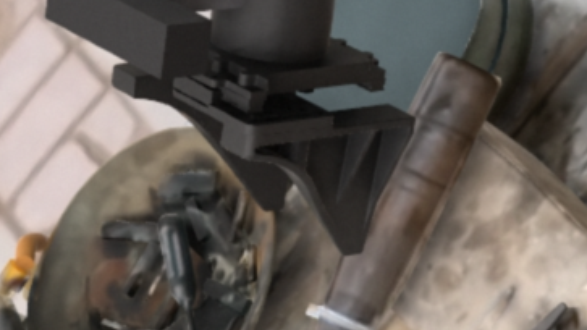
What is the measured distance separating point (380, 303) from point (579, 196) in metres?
0.130

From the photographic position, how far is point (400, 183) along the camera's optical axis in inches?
56.05

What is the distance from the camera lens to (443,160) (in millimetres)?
1423

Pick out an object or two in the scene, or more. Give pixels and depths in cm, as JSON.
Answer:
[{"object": "soldering iron", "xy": [358, 300], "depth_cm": 142.7}]

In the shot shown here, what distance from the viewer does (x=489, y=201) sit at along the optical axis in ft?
4.707

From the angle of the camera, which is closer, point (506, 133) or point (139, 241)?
point (506, 133)

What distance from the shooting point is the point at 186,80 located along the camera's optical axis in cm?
132.2

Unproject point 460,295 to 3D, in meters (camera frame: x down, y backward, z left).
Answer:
(0.065, -1.426, -0.083)

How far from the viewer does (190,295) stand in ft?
5.178

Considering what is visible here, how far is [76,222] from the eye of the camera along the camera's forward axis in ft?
5.465

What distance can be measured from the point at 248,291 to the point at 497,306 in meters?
0.203

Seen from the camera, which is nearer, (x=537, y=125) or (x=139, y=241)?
(x=537, y=125)

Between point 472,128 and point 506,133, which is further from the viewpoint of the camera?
point 506,133

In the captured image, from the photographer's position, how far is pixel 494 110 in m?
1.528

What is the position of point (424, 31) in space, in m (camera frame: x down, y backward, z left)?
(-0.072, -1.548, -0.070)

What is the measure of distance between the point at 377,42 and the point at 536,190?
0.584 ft

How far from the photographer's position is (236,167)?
1.408 meters

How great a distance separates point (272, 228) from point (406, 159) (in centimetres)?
15.6
